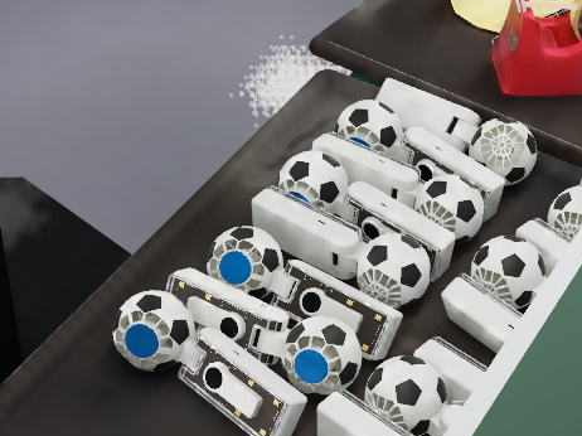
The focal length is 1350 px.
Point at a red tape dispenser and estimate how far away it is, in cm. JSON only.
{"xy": [533, 39], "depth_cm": 136.2}
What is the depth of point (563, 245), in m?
1.176
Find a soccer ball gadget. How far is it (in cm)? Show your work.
Position in the image: (159, 338)
Edge pixels: (119, 309), (298, 419)
Size in the image = sqrt((298 - 119)^2 + (419 - 309)^2) = 210 px
Real size ≈ 16.7 cm
Distance from the camera = focal length * real size / size in the image = 1350 * 16.7 / 210 = 107.4 cm
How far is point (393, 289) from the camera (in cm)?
114.2
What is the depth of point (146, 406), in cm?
106.5
